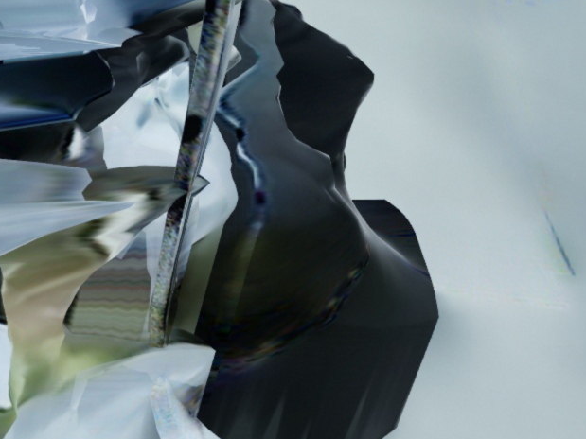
(1) Tell me how far into the scene the point at x=141, y=184 sits, measured from the camera.
Solution: 2.03 metres
(2) Say which is more distant from the camera: the point at x=58, y=342 or the point at x=62, y=57.
Solution: The point at x=58, y=342
(3) Measure how far the point at x=58, y=342 and the point at x=327, y=357 are from each other.
Solution: 0.26 metres
(4) Is it the case that the point at x=237, y=359 is closer to the camera than the point at x=8, y=114? (Y/N)
Solution: N
(5) What depth does the camera see the point at x=301, y=107 at?
Solution: 2.21 metres
